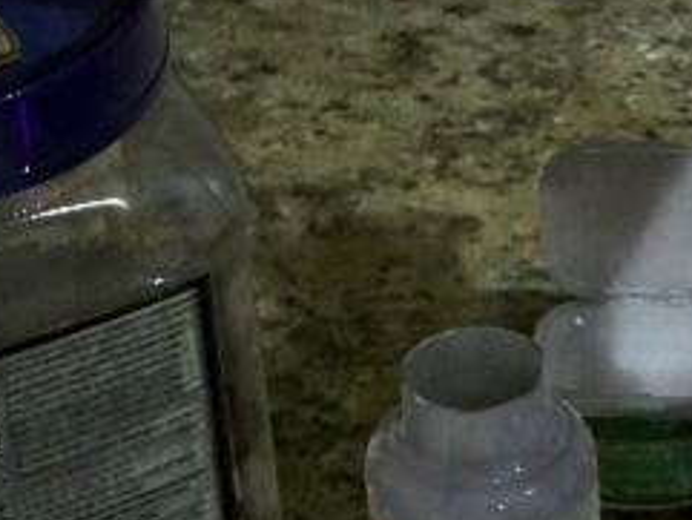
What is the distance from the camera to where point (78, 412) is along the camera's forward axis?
0.62m

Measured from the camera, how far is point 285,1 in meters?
0.97

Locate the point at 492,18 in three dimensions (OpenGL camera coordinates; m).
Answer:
(0.049, 0.080, -0.950)

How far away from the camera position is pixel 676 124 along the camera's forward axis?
0.88m

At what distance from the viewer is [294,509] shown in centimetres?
73.7

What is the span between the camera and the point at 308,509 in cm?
73.7

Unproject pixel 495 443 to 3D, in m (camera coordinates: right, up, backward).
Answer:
(0.031, -0.038, -0.595)

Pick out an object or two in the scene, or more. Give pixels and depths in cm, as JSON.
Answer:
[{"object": "small white case", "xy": [656, 242], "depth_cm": 74.8}]

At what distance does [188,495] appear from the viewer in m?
0.64

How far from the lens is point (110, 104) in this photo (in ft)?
1.96

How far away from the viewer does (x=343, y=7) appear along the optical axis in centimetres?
96.5
